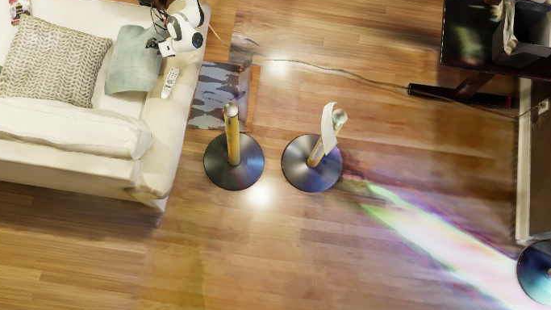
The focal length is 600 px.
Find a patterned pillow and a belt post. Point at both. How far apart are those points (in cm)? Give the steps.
Patterned pillow: pixel (39, 54), depth: about 304.7 cm
Belt post: pixel (315, 171), depth: about 354.5 cm
Gap across the image: about 156.8 cm
Depth gap = 354.5 - 304.7 = 49.8 cm
Distance = sqrt(gap across the image^2 + depth gap^2) = sqrt(156.8^2 + 49.8^2) = 164.5 cm
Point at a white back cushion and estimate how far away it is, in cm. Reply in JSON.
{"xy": [106, 134], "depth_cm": 268.9}
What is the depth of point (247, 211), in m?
3.505
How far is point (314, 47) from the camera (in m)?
3.797
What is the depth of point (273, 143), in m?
3.620
